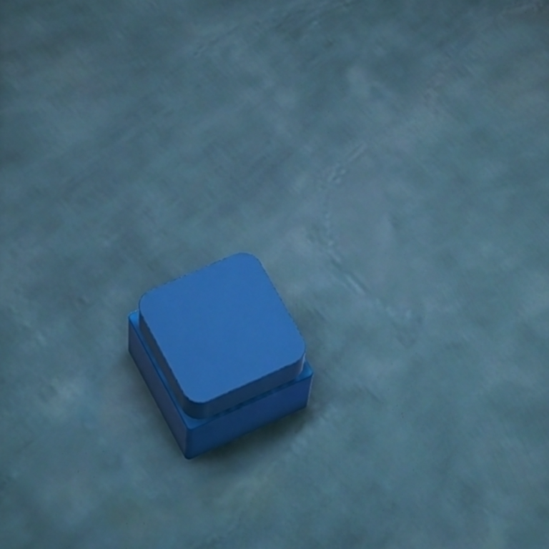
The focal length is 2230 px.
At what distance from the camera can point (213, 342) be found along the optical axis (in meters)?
0.973

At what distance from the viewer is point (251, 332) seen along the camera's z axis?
3.203 feet

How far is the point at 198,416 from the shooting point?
97.3 cm

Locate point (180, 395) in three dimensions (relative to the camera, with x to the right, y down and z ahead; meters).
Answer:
(-0.041, 0.053, 0.969)

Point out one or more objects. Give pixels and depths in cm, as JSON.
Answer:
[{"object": "blue block", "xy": [240, 328], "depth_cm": 97.7}]

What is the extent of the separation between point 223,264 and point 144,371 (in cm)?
6.4

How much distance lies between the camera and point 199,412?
969 mm

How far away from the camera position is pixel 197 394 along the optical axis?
0.962 meters

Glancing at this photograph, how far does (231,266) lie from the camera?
99.0cm

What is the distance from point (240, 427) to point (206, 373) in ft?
0.150

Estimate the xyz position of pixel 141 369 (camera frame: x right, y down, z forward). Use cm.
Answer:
(-6.1, 4.3, 101.8)

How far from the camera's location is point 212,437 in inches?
39.21

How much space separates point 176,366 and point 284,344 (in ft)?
0.157

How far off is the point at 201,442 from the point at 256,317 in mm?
63

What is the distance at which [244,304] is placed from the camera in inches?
38.67
